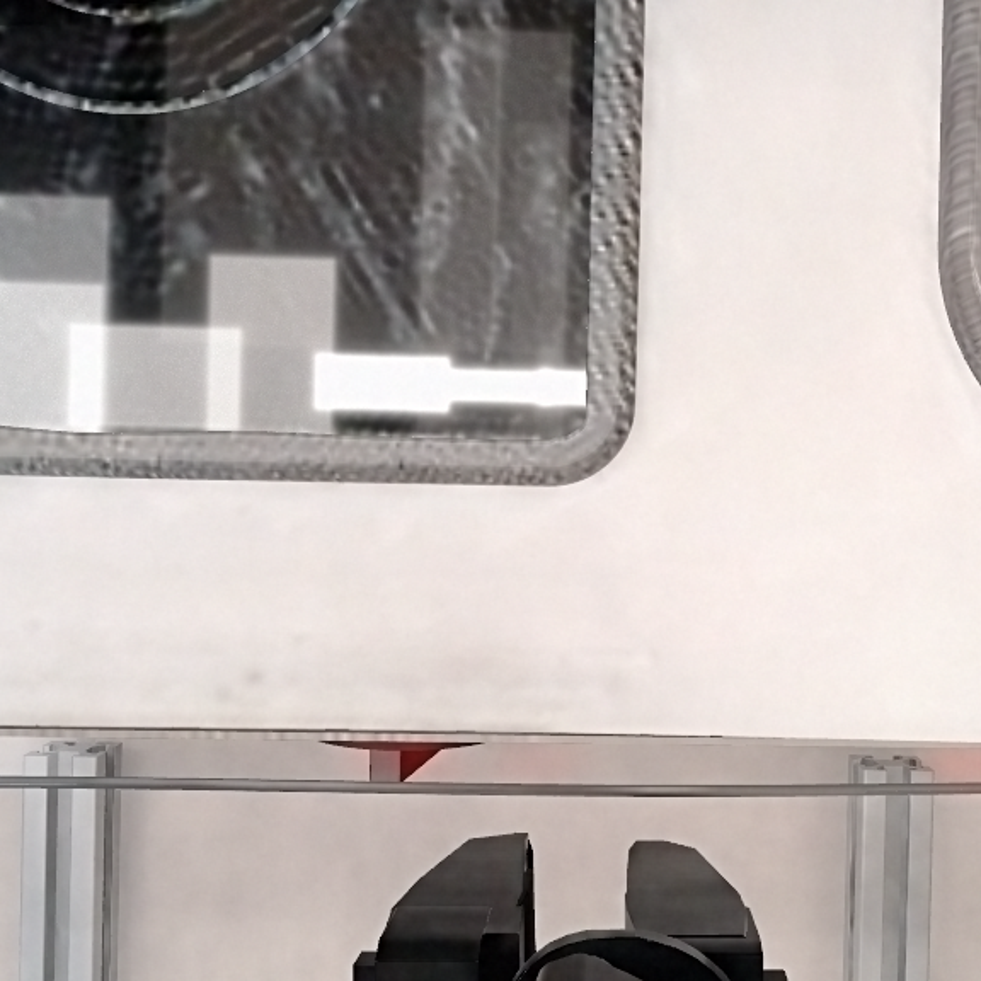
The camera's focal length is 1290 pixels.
(1) How far do the fingertips need to slide left or right to match up with the spot at pixel (922, 298)?
Solution: Best guess: 5.6 cm right.
(2) How far do the fingertips need to slide left or right to match up with the spot at pixel (779, 128)?
Solution: Best guess: 3.3 cm right.
(3) How far do the fingertips need to slide left or right to match up with the spot at pixel (925, 317)?
Solution: Best guess: 5.7 cm right.
(4) Suppose you drive the end effector forward by 3 cm. Would you still come up short of the spot at pixel (922, 298)?
Solution: No.
(5) Self-check: in my camera frame, up or down to aim at the spot at pixel (779, 128)?
Solution: Up, as the camera sees it.
